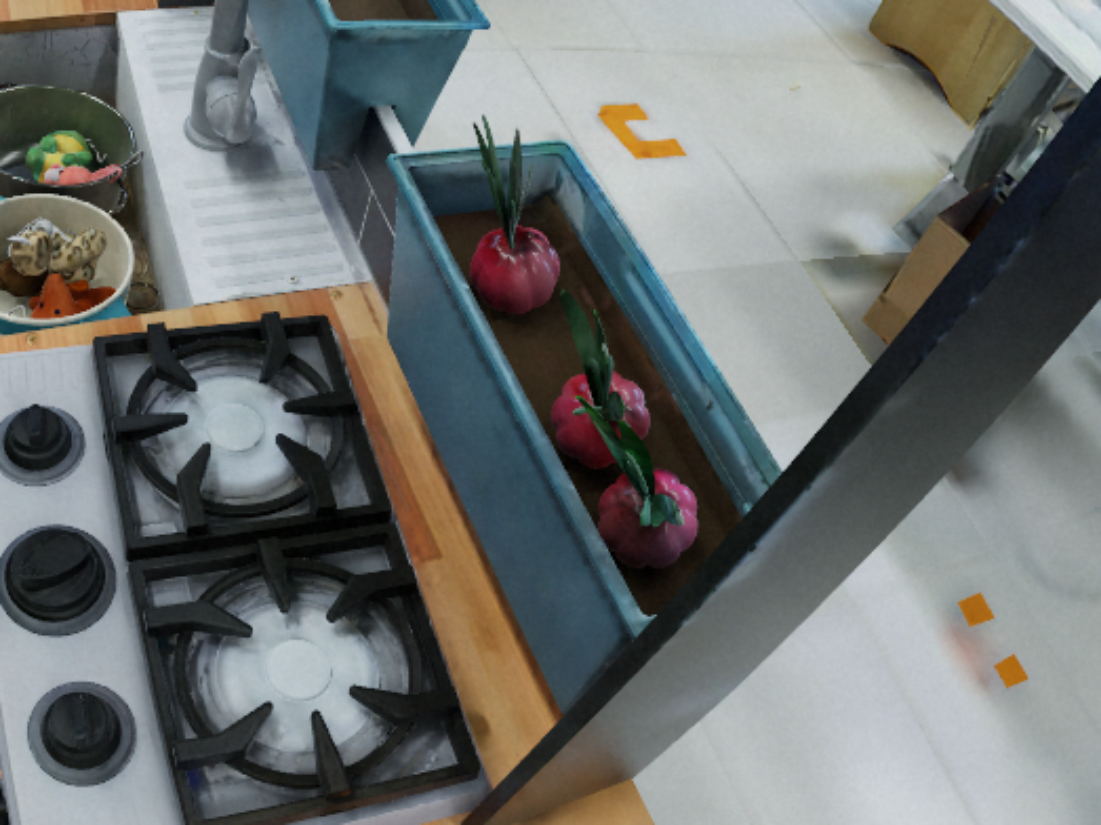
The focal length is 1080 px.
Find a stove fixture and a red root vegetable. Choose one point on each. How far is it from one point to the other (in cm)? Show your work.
Stove fixture: pixel (135, 426), depth ≈ 51.7 cm
Red root vegetable: pixel (504, 259), depth ≈ 48.0 cm
Gap in the image plane ≈ 20.3 cm
Depth gap = 51.7 - 48.0 = 3.7 cm
Distance = √(gap in the image plane² + depth gap²) = √(20.3² + 3.7²) = 20.6 cm
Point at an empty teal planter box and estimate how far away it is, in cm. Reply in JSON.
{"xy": [392, 3], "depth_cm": 66.1}
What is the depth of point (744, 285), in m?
1.728
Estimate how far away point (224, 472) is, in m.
0.535
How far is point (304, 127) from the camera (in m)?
0.652
